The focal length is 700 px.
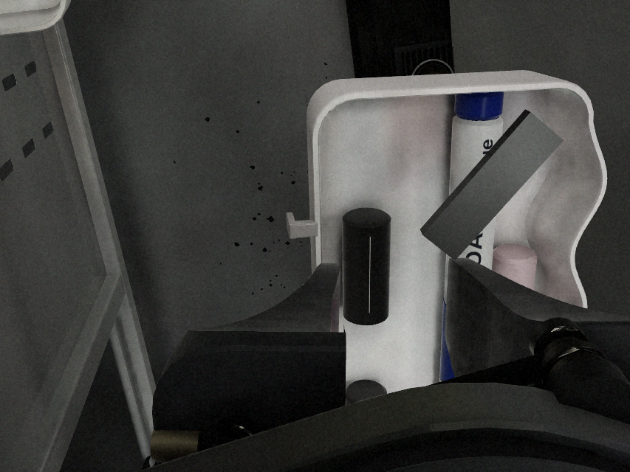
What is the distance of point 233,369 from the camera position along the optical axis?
0.09m

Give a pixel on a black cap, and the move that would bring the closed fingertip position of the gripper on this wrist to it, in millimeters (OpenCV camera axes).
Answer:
(365, 245), offset (-2, -12, 58)

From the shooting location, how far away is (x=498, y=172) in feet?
0.43

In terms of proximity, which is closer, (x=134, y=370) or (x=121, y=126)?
(x=134, y=370)

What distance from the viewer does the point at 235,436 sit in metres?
0.08

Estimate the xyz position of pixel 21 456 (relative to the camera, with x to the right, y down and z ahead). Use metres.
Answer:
(-0.147, 0.111, 0.356)

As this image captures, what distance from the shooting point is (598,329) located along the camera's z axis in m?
0.09

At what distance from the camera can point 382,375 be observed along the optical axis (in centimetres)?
25.8

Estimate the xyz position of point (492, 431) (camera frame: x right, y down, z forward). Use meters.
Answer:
(0.016, 0.018, 0.064)

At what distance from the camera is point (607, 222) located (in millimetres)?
548

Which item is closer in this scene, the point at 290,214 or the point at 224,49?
the point at 290,214

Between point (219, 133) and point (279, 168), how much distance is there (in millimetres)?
90

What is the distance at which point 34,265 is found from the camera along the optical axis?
40.6cm

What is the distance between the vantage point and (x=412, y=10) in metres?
0.81

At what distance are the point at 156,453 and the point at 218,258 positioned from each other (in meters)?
0.89

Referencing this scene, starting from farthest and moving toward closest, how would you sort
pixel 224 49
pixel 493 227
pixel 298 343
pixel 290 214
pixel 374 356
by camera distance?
pixel 224 49 → pixel 374 356 → pixel 493 227 → pixel 290 214 → pixel 298 343

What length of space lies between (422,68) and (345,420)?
768 mm

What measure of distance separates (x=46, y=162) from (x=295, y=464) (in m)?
0.42
